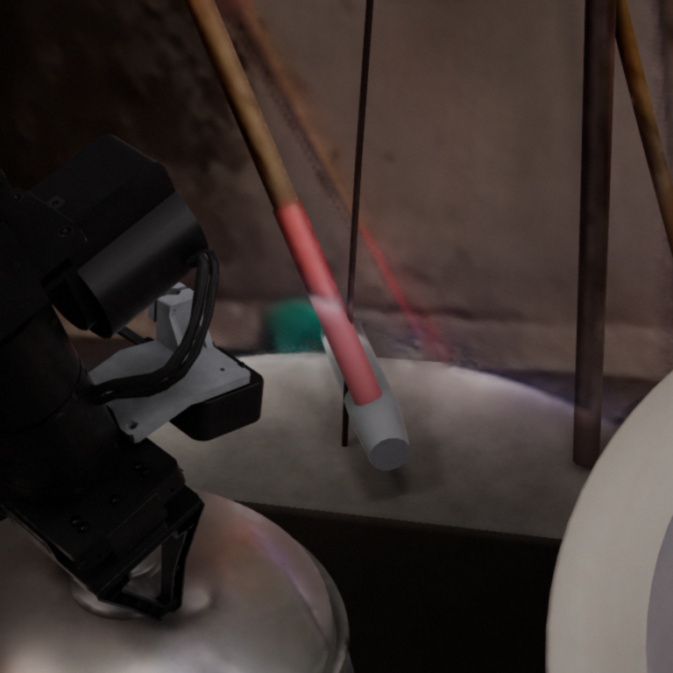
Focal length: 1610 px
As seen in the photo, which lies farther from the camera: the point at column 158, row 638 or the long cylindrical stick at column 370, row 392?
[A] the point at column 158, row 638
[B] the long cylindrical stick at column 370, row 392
B
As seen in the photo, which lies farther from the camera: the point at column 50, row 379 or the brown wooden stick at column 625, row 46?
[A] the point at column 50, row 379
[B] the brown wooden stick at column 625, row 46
B
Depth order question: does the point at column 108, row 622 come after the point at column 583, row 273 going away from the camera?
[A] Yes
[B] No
B
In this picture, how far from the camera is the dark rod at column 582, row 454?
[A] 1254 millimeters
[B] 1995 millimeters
A
